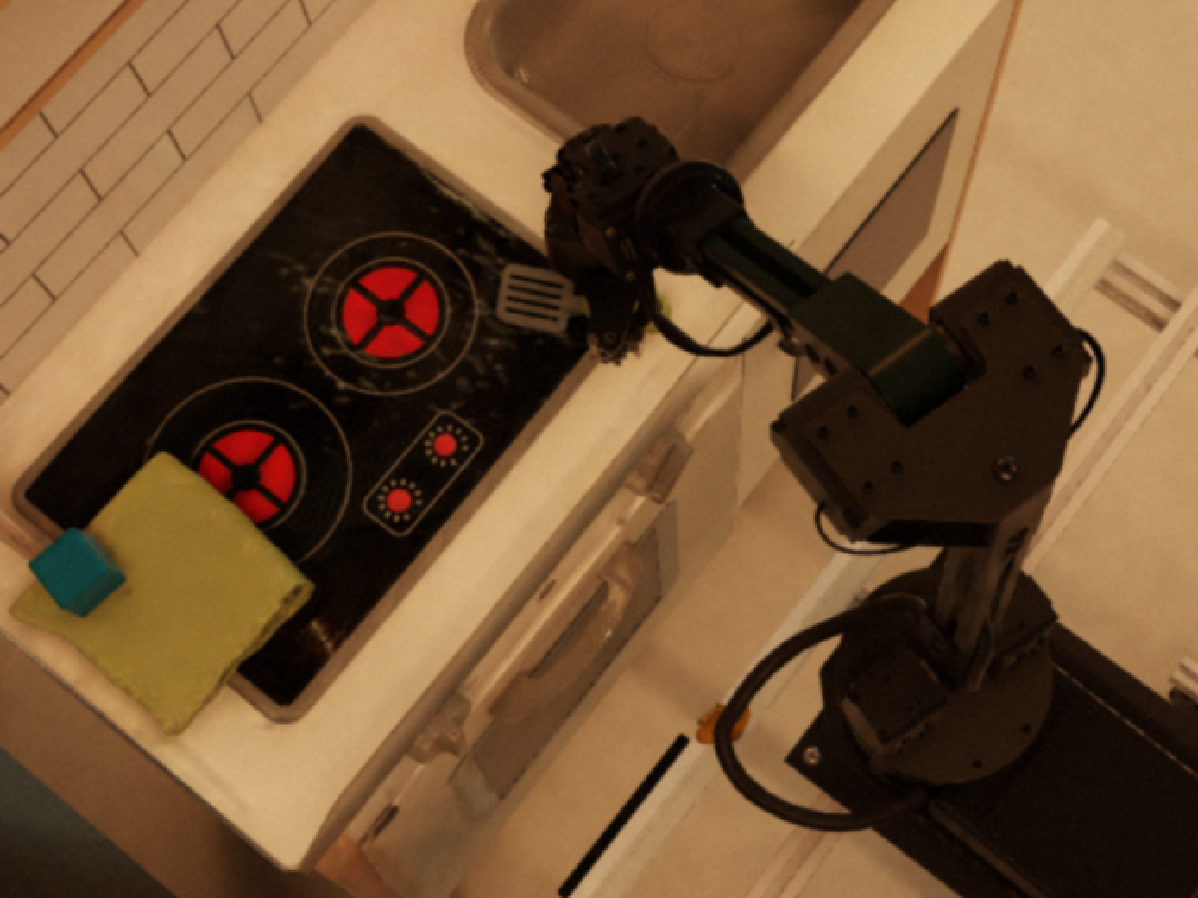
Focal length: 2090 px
- proximity winner the oven door at (549, 715) vs the blue block at (69, 560): The blue block
- the blue block at (69, 560) aperture needed: 3 cm
